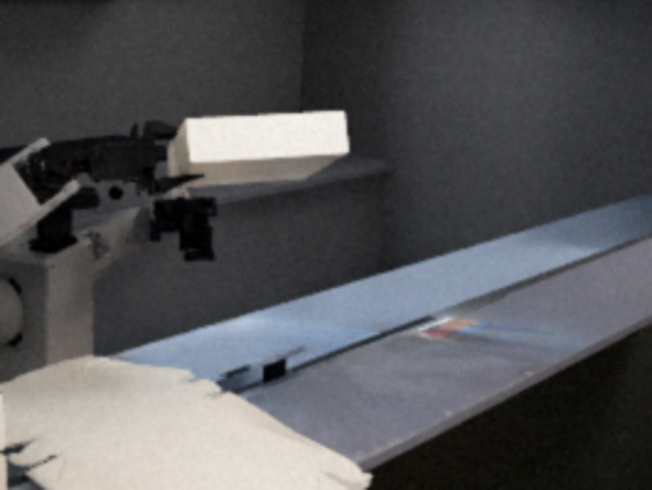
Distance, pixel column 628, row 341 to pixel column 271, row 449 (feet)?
~4.9 feet

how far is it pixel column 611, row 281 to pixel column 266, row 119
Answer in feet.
It comes to 3.6 feet.

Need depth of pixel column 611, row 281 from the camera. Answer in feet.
It's 7.3 feet away.

